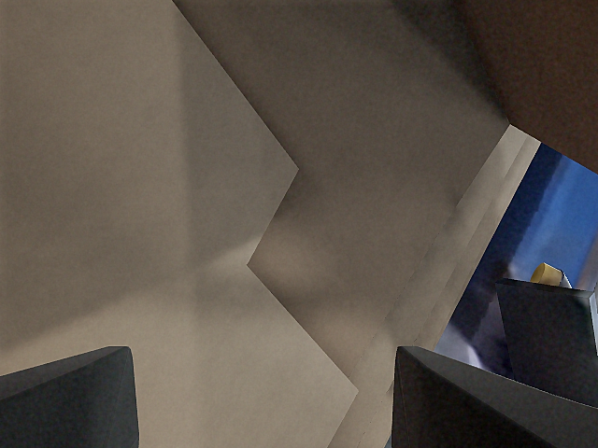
- camera-nearest of the point at (225, 169) and the point at (416, 388): the point at (416, 388)
- range to the point at (379, 11): 25.7cm
- the point at (390, 384) distance from viewpoint: 28.9cm
- sensor-to-point at (15, 99) distance: 16.7cm
- the point at (186, 286) depth (from camera): 20.4cm
